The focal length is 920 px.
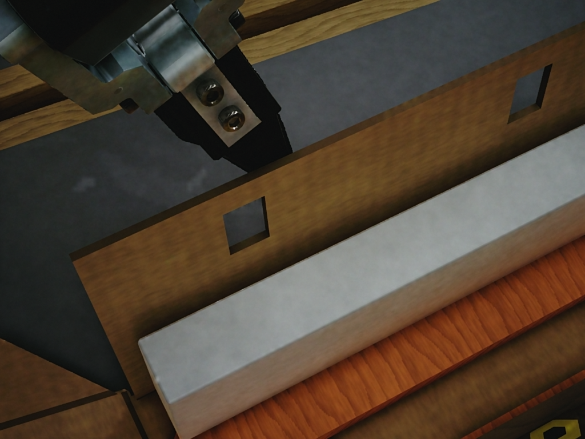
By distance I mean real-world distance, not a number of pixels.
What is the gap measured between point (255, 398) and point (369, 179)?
72 mm

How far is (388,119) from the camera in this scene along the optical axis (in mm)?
236

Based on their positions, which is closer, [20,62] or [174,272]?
[20,62]

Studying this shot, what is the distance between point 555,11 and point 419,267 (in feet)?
0.518

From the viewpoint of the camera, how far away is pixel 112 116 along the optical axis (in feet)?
1.093

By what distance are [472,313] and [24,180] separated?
0.521 feet

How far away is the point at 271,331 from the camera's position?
243 millimetres

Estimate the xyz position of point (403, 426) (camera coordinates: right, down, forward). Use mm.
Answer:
(34, 63, 280)

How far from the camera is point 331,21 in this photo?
355mm

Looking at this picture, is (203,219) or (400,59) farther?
(400,59)

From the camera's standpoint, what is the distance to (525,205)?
26.1 cm

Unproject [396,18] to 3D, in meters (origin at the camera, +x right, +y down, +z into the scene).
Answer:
(0.040, -0.078, 0.356)

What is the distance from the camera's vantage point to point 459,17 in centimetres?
35.7

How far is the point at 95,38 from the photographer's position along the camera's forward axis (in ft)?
0.455

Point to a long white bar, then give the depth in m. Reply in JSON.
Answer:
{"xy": [383, 320], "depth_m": 0.267}

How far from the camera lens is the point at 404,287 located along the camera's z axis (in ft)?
0.823

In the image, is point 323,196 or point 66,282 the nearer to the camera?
point 323,196
